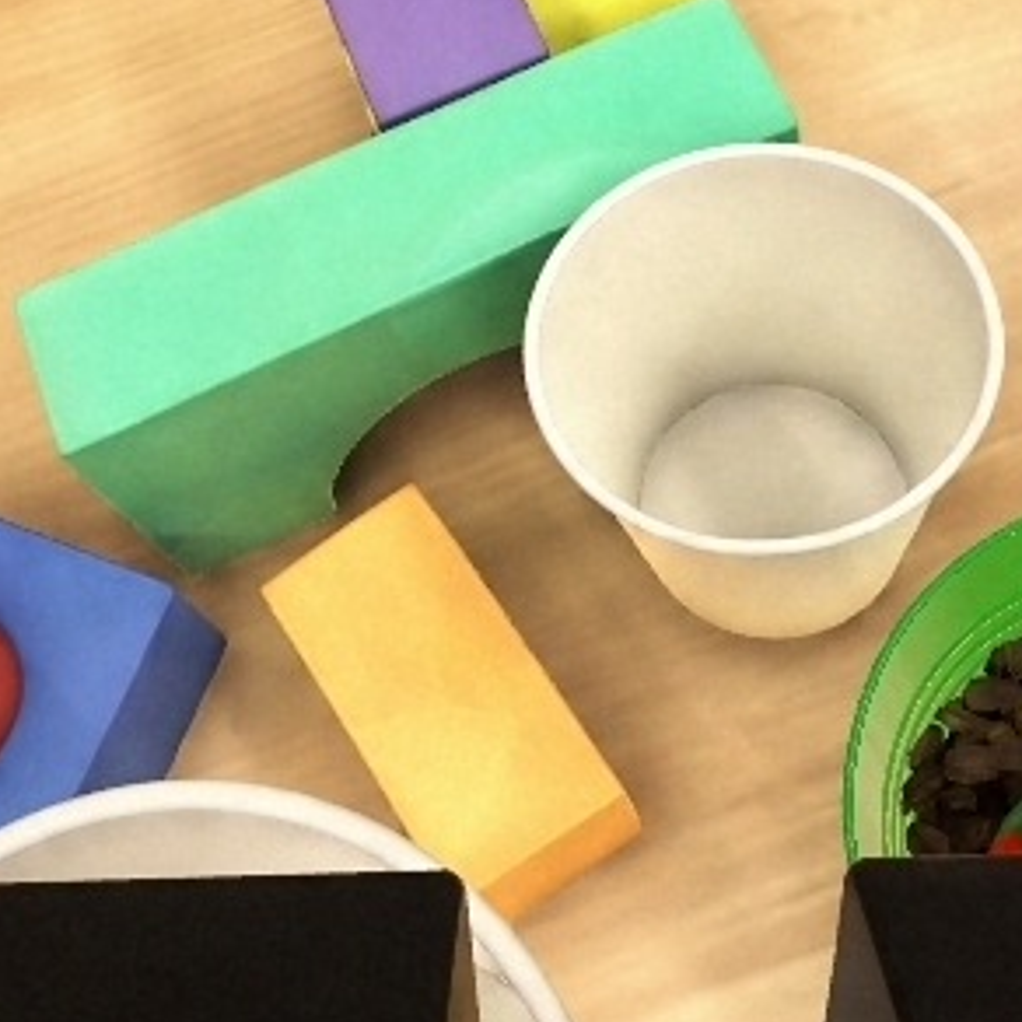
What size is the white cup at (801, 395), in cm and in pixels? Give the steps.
Real span: about 8.0 cm
Edges: (602, 196), (923, 517)
Span in pixels = sqrt((923 - 602)^2 + (517 - 196)^2) = 454 px
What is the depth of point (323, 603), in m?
0.35
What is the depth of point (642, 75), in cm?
35.0
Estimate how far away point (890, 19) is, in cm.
43.5
